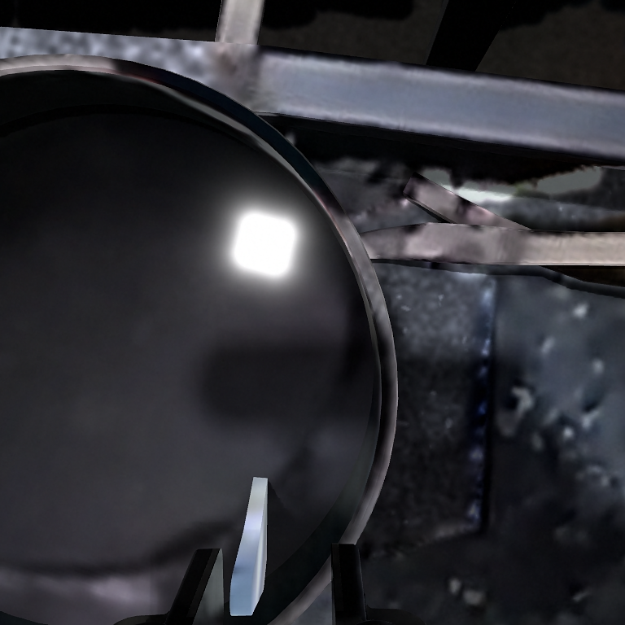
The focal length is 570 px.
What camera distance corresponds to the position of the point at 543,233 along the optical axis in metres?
0.303

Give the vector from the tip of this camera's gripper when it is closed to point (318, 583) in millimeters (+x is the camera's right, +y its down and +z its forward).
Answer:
(11, 8, 16)

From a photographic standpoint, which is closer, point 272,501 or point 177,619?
point 177,619

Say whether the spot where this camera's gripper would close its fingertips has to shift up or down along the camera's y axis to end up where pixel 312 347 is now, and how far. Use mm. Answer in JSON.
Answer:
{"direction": "up", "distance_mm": 59}

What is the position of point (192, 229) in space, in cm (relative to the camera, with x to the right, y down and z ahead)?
(-4.3, -3.0, 20.4)

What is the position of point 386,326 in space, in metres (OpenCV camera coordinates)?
(0.021, 0.004, 0.167)

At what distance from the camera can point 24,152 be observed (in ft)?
0.674

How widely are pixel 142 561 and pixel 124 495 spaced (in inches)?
0.99

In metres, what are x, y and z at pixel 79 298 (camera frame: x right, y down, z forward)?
(-0.084, -0.005, 0.206)

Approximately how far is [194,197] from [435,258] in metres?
0.164

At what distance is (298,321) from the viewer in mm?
203

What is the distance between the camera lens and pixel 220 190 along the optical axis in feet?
0.667

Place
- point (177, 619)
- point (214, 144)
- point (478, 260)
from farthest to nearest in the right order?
1. point (478, 260)
2. point (214, 144)
3. point (177, 619)

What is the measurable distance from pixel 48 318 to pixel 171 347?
4.6 centimetres

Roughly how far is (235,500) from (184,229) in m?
0.098

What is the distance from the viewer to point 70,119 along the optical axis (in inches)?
8.05

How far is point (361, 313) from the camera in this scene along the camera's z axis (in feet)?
0.663

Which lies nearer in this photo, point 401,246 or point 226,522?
point 226,522

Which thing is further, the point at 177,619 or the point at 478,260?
the point at 478,260

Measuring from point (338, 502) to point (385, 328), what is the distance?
7.1 cm

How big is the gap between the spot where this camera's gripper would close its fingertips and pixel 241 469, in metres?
0.057

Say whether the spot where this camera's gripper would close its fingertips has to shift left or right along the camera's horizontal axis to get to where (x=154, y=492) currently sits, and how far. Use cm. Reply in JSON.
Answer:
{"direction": "left", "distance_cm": 4.8}

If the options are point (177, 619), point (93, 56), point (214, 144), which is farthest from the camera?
point (214, 144)

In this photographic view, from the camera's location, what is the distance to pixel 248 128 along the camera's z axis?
0.169m

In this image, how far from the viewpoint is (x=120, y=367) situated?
20.6cm

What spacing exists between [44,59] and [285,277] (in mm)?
99

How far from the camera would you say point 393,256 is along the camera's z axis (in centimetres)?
33.3
